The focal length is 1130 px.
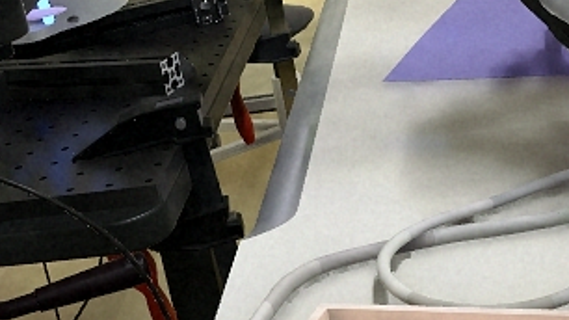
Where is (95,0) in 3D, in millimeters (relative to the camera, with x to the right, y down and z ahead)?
(-177, -149, 1060)

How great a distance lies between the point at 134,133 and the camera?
851mm

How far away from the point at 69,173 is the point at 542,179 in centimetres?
33.8

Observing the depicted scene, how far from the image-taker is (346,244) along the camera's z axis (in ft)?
2.39

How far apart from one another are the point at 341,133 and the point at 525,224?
9.58 inches

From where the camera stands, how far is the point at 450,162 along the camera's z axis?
82.0 cm

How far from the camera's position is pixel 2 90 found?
1.04m

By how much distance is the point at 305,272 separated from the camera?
2.230 ft

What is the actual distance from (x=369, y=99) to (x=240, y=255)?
0.28 metres

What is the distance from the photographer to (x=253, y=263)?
72.6 centimetres

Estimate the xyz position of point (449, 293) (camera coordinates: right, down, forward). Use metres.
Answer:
(0.094, 0.076, 0.650)

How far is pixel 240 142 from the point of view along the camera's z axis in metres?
2.66

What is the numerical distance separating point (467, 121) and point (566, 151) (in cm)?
10.2

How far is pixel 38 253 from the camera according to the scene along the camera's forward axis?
78.8 centimetres

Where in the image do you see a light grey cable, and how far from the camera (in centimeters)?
(445, 233), 70.1 centimeters
